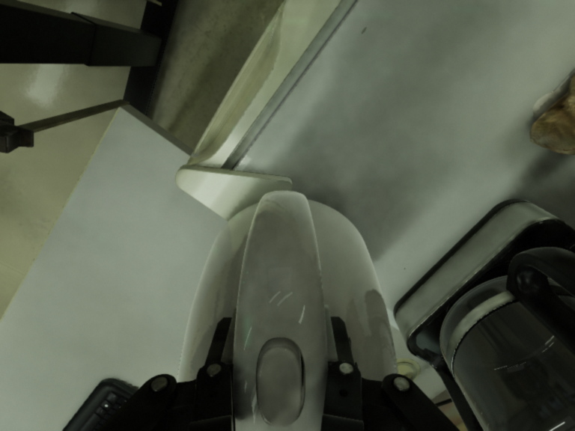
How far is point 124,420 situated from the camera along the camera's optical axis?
0.102m

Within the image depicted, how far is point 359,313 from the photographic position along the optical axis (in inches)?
7.51

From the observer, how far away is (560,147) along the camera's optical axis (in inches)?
11.06

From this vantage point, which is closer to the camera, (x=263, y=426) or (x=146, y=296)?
(x=263, y=426)

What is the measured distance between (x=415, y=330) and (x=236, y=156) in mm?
264

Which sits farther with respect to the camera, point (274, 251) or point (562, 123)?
point (562, 123)

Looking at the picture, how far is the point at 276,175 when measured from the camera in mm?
327

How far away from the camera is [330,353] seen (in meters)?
0.128

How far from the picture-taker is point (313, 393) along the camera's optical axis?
0.120m

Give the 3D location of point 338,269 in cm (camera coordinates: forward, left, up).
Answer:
(21.5, -3.4, -3.5)

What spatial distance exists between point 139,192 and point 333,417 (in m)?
0.448

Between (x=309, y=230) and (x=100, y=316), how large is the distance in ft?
1.840

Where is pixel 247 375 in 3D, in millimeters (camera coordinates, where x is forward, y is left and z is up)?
(119, 15, -58)

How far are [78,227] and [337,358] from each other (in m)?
0.497

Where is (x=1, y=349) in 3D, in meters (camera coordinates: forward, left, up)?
(0.592, 0.518, -0.244)

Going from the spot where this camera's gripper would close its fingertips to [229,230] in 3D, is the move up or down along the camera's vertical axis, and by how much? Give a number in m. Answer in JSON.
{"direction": "up", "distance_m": 0.040}

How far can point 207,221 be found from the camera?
493 mm

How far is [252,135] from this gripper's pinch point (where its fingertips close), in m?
0.208

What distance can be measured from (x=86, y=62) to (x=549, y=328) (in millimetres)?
803

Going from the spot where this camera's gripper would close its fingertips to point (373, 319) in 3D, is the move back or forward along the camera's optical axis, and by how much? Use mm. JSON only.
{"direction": "forward", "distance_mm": 32}

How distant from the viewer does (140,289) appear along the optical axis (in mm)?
542

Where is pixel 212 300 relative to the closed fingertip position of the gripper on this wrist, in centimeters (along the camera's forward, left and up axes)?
(4.0, 4.4, 0.0)

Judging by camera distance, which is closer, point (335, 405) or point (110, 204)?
point (335, 405)

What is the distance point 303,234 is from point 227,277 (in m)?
0.092

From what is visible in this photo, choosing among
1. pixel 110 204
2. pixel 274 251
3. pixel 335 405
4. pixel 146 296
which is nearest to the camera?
pixel 335 405

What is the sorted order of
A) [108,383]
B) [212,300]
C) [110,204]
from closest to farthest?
[212,300], [110,204], [108,383]

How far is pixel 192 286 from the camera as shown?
54.1cm
